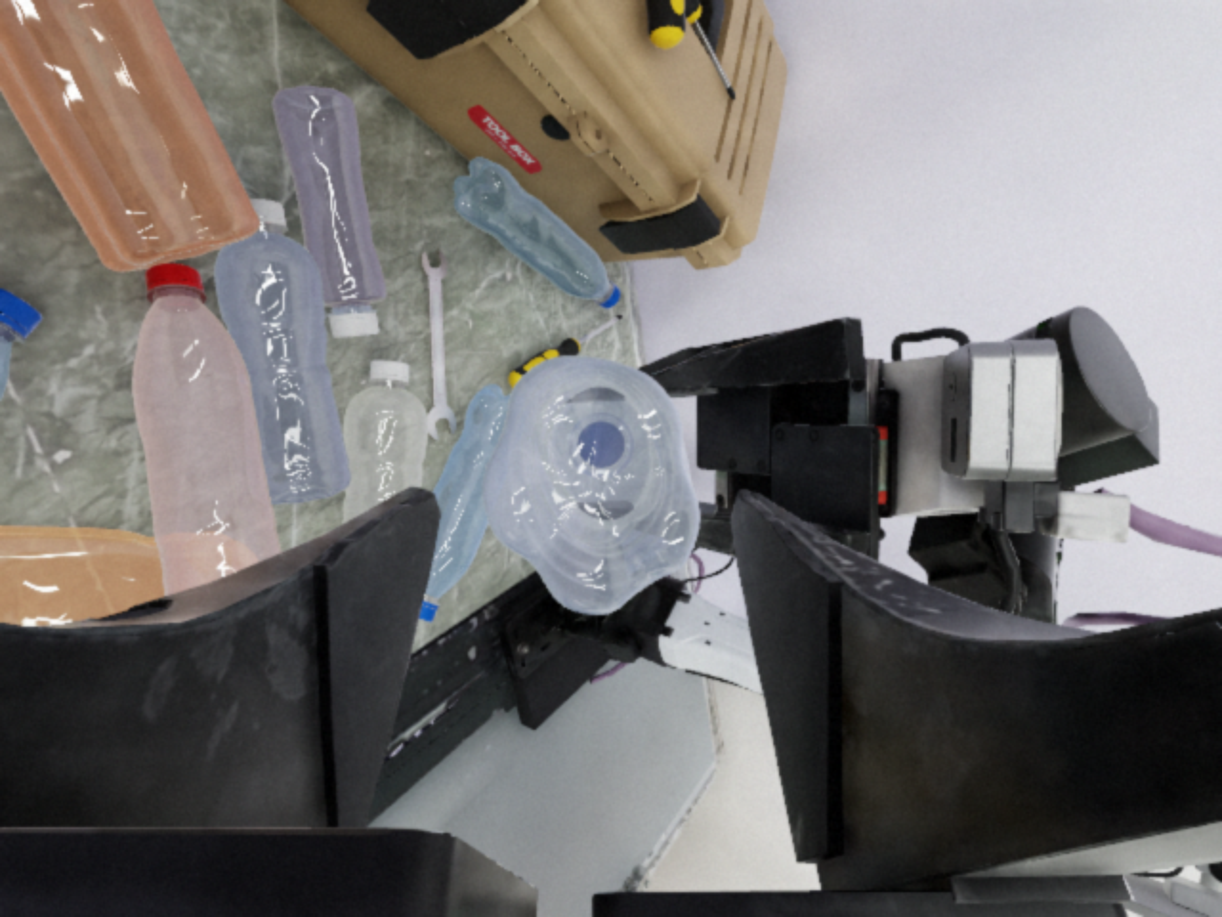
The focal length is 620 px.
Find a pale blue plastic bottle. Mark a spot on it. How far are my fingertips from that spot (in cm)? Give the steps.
Where the fingertips would meet: pixel (584, 486), depth ≈ 14.5 cm
Pale blue plastic bottle: pixel (606, 499), depth ≈ 13.3 cm
Ahead = object depth − fingertip depth = 13.3 − 14.5 = -1.2 cm
Right of the fingertips ≈ 0.5 cm
Down from the fingertips ≈ 0.2 cm
Straight-line distance = √(ahead² + right² + down²) = √((-1.2)² + 0.5² + 0.2²) = 1.3 cm
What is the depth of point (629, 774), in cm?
87.3
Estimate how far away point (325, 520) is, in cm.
50.2
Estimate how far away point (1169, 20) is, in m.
0.500
